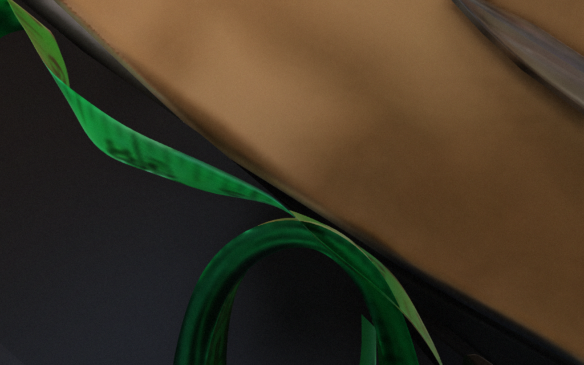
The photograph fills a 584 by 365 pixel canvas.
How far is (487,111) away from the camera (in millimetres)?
193

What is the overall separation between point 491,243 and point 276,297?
8.5 cm

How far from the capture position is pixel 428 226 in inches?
7.41

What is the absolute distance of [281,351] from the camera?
0.559ft

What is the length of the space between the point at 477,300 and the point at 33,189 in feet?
0.551

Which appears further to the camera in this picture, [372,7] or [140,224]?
[372,7]

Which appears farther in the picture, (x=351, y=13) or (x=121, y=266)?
(x=351, y=13)

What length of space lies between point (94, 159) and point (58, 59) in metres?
0.073

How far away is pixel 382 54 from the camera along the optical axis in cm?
19.5

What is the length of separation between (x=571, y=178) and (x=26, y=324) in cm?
20.8

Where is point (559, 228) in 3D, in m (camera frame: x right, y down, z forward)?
(0.102, 0.018, 0.189)

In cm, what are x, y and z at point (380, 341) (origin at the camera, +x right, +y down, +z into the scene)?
(1.7, 3.0, 9.2)

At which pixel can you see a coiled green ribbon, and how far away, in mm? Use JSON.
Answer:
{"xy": [235, 258], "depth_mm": 95}

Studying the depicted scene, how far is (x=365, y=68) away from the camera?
194mm

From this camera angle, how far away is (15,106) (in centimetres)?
18.0

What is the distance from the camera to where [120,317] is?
0.172 metres

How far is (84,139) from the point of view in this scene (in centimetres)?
17.8
